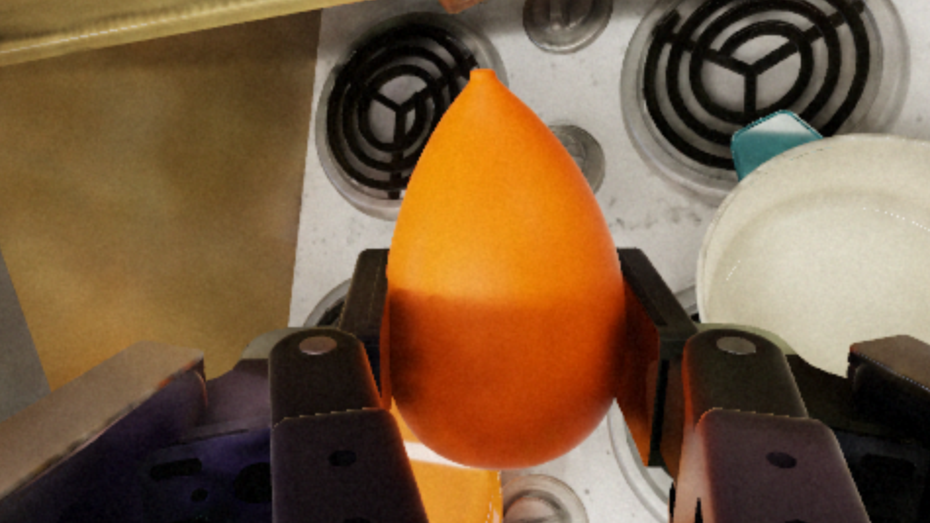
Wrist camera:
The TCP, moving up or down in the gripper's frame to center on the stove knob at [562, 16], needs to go 3 centimetres up.
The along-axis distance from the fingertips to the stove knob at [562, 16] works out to 31 centimetres.
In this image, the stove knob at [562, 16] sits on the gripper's right.
